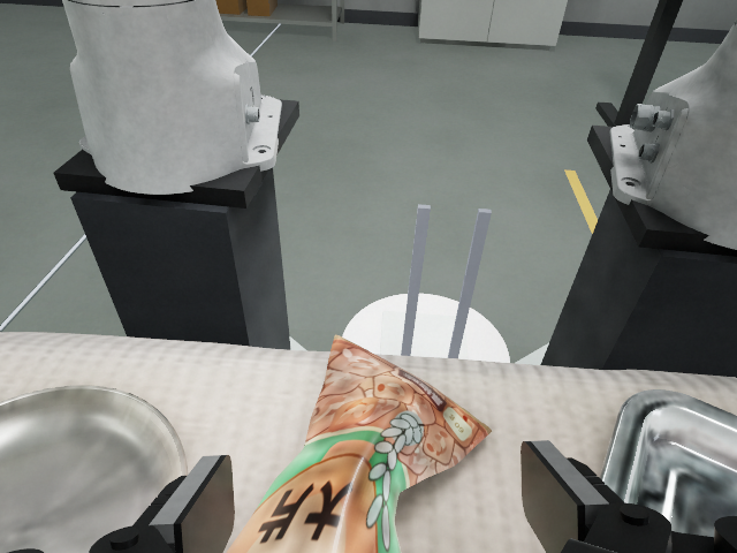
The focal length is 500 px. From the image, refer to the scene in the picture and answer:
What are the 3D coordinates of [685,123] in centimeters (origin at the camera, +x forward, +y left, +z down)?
(38.7, -24.5, -11.8)

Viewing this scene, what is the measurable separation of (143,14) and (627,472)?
410 mm

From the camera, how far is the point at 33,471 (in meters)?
0.24

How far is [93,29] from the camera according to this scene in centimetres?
35.7

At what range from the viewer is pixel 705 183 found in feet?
1.28

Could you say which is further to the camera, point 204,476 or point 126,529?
point 204,476

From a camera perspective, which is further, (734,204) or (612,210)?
(612,210)

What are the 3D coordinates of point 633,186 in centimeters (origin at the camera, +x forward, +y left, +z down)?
(45.2, -24.0, -8.2)

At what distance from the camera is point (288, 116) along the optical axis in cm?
54.1

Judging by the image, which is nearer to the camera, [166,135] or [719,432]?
[719,432]

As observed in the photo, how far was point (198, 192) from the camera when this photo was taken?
1.409ft

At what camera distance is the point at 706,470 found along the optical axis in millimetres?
257

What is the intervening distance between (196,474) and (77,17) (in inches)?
14.55

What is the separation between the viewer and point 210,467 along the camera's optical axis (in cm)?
12.8

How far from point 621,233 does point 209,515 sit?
0.47 meters

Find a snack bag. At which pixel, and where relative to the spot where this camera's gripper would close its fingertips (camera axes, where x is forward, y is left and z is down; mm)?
(401,417), offset (88, -13, 8)

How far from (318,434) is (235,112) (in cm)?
29.6

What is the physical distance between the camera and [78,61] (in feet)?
1.30
